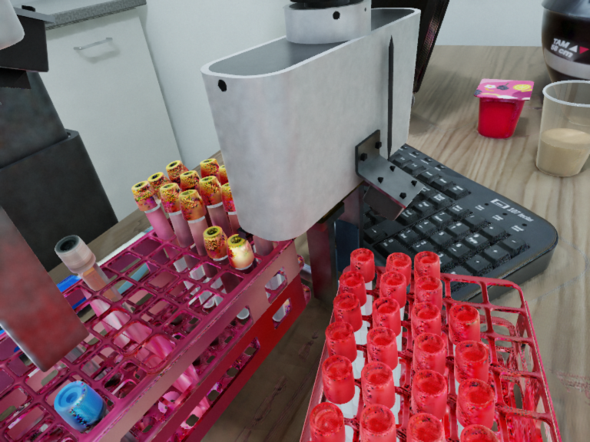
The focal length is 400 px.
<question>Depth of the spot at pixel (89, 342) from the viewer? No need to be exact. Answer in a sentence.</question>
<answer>The depth is 0.3 m.</answer>
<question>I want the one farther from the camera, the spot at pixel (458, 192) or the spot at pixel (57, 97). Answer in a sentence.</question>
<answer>The farther one is the spot at pixel (57, 97).</answer>
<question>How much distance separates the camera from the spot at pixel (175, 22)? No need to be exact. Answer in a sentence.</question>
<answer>Its depth is about 1.4 m.</answer>
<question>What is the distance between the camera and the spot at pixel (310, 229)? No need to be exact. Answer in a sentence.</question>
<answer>That's 0.3 m.</answer>
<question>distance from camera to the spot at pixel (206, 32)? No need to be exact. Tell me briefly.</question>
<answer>Looks like 1.3 m.</answer>
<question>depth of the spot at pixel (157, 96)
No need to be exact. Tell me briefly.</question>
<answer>Around 1.5 m.</answer>
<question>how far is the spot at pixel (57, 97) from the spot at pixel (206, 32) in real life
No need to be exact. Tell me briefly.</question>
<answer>Roughly 0.5 m.</answer>
